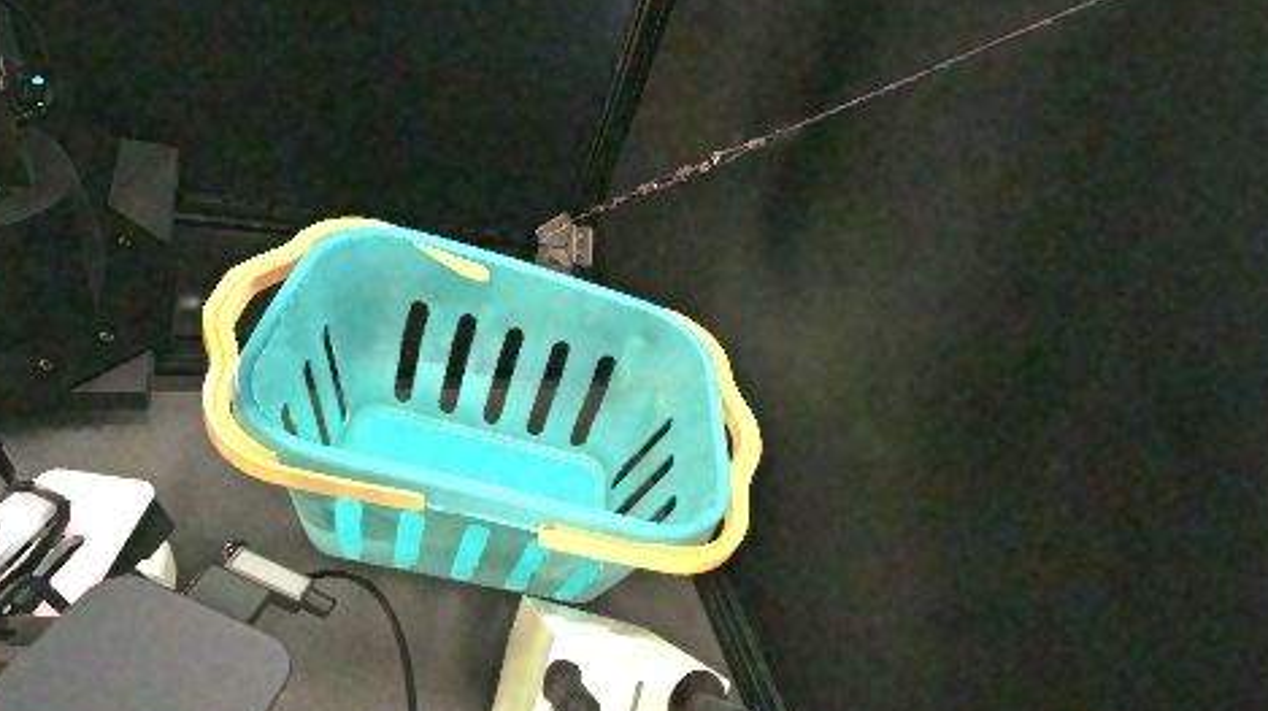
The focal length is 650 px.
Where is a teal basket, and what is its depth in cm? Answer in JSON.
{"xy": [458, 496], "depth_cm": 28.3}
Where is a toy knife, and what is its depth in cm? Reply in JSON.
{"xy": [566, 677], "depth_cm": 22.8}
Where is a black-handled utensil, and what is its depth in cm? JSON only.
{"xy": [696, 693], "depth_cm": 25.3}
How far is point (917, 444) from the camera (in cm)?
31.8
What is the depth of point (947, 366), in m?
0.30
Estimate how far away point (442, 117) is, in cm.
53.0
